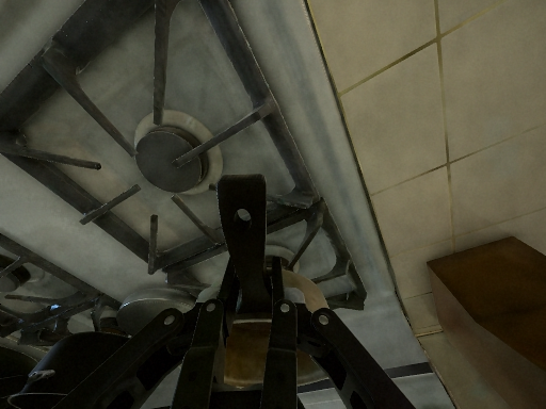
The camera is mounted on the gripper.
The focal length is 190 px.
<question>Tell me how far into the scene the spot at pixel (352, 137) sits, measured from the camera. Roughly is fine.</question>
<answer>~18 centimetres</answer>
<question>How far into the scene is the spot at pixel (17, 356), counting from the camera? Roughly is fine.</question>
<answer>~42 centimetres</answer>
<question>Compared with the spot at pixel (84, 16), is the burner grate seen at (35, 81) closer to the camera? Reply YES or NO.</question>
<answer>NO</answer>
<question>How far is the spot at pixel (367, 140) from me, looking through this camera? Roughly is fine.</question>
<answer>~18 centimetres</answer>
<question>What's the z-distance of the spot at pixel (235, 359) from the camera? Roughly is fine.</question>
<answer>~23 centimetres</answer>
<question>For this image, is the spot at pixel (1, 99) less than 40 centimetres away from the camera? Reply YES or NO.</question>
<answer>YES</answer>
